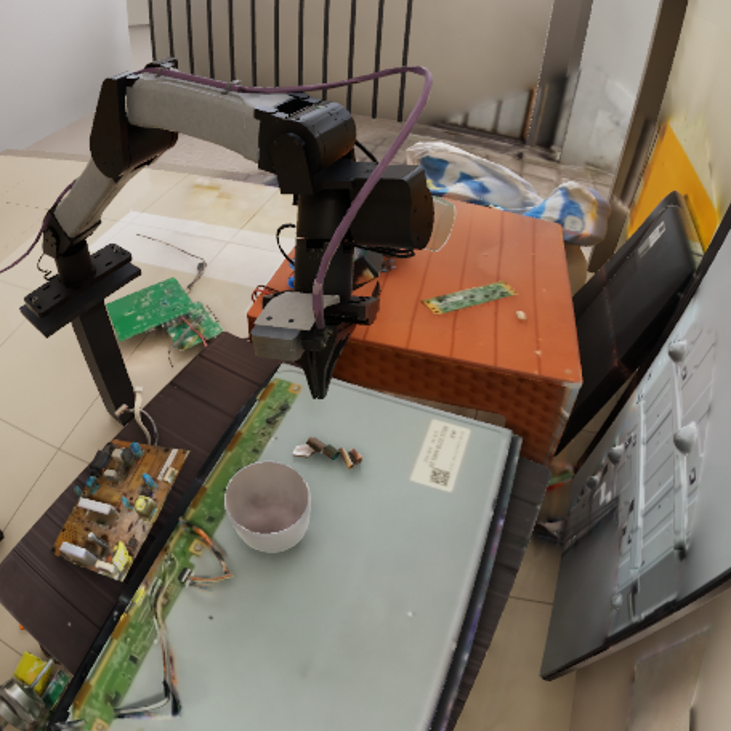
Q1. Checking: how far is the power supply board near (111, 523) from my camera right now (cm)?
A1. Approximately 48.6 cm

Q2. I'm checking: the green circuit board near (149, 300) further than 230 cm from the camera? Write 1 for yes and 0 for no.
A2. 0

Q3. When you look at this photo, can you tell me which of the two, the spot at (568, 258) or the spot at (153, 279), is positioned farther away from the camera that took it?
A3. The spot at (153, 279)

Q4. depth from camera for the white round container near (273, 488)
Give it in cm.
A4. Approximately 52.3 cm

